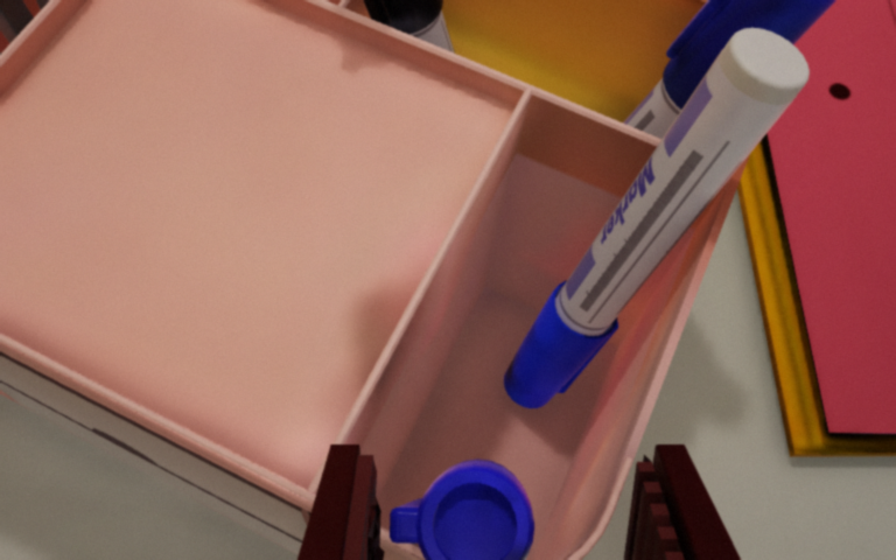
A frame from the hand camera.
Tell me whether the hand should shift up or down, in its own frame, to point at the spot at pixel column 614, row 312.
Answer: down
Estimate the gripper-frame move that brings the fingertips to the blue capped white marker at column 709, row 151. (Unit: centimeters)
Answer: right 3.9; up 3.5; forward 5.3
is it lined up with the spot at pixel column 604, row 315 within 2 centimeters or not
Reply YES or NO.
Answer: NO
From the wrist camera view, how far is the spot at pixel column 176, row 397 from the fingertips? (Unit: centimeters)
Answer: 6.8
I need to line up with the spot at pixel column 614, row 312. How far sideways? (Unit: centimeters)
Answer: right 3.1
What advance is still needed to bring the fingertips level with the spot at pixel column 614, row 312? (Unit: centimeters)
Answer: 7.9
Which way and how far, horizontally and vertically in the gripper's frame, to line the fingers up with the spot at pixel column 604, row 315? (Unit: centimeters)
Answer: right 2.8; down 1.4
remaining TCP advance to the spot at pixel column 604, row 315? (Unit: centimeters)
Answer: 7.9
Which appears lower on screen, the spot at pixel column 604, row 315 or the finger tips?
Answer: the finger tips
